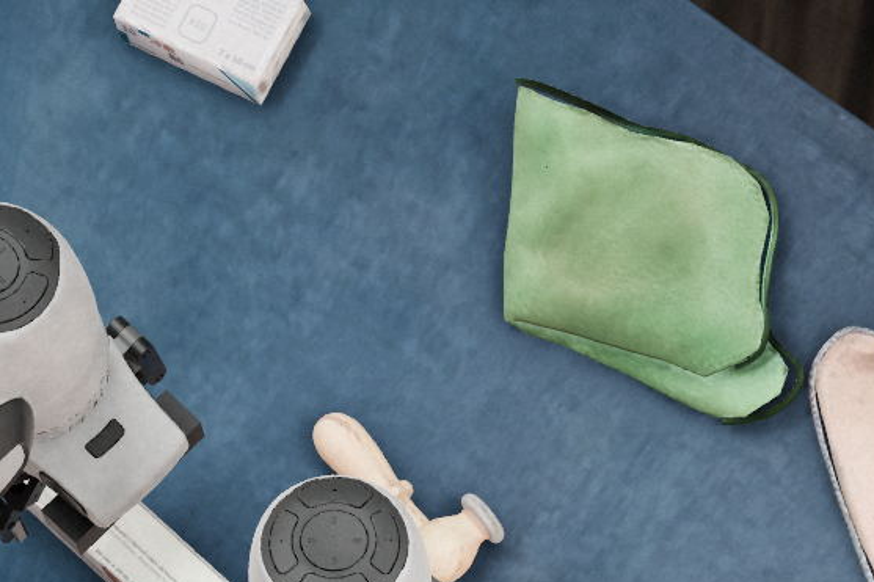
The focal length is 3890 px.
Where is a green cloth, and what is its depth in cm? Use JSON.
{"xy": [619, 220], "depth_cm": 227.1}
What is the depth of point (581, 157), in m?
2.252
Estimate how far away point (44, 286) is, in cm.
182.9
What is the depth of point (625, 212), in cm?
227.2
